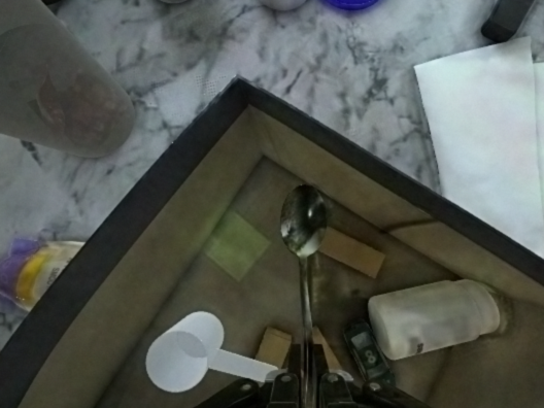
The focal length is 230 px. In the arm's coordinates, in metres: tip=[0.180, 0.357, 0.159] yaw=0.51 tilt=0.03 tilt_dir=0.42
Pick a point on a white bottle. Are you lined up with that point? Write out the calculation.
White bottle: pixel (429, 319)
Going straight down, the gripper lands at: (300, 319)
Gap right in the image ≈ 0.100 m
Gap up in the image ≈ 0.016 m
Image right, in the arm's axes = (cos(yaw), sin(yaw)) = (cos(0.51), sin(0.51)) = (0.873, 0.488)
Image up, in the arm's axes = (-sin(yaw), cos(yaw)) = (-0.488, 0.873)
Move = gap right · image right + gap up · image up = 0.100 · (0.873, 0.488) + 0.016 · (-0.488, 0.873) = (0.079, 0.063) m
Target = tip + move = (0.180, 0.357) + (0.079, 0.063) = (0.259, 0.420) m
Distance to move = √(0.079² + 0.063²) = 0.101 m
Lined up (within 0.02 m)? 0.101 ≥ 0.02, so no
